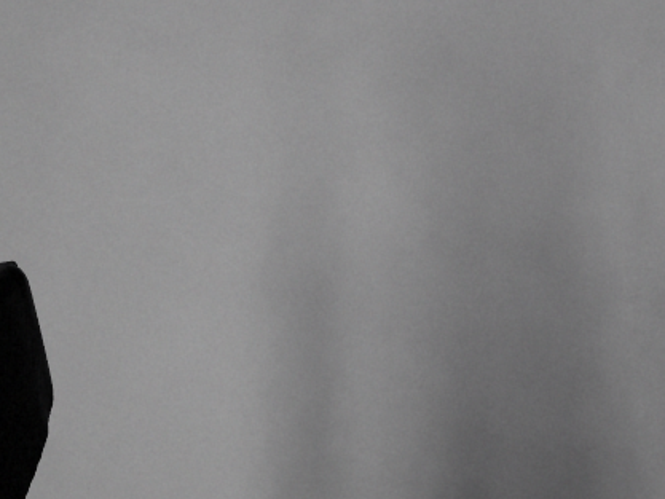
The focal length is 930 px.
Operator: Is point 21,408 out past 20 centimetres from the camera? (yes/no)
Robot: no
Operator: Depth estimate for point 574,15, please.
Robot: around 37.4 centimetres
Operator: From the camera, how far is point 527,32?
Robot: around 37.1 centimetres
Operator: Point 509,370 to point 452,123, how far?
Robot: around 9.8 centimetres
Operator: Distance of point 507,77 from the lens?
Robot: around 36.3 centimetres
Operator: Range to point 171,231?
Robot: around 34.0 centimetres
Operator: Determine the distance from point 527,32 to point 21,408.
Robot: around 30.7 centimetres
Operator: How far from the camera would you say point 452,123 is?
Robot: around 35.6 centimetres
